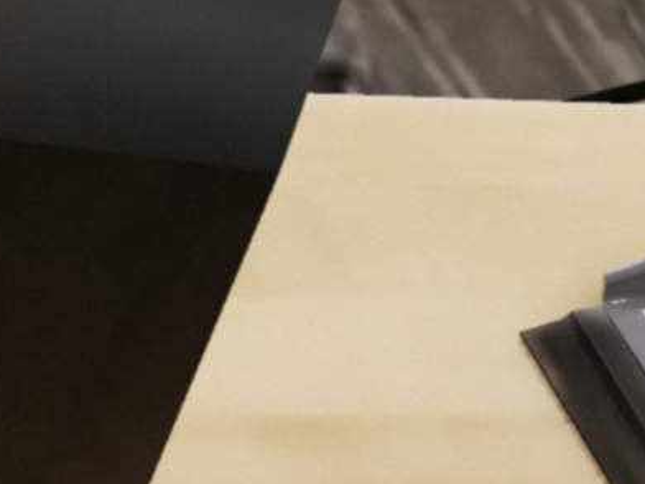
Prompt: i need the depth for the spot at pixel (565, 244)
Measure in centimetres. Roughly is fine. Format: JSON
Response: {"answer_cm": 69}

Prompt: Compute the depth of the spot at pixel (203, 338) in camera coordinates. Measure in centimetres. Roughly is fine. Format: JSON
Response: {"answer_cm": 48}

Prompt: If I'm looking through this camera, how far away is the spot at pixel (473, 247), in centimetres? Roughly is fine. Format: JSON
Response: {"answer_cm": 69}

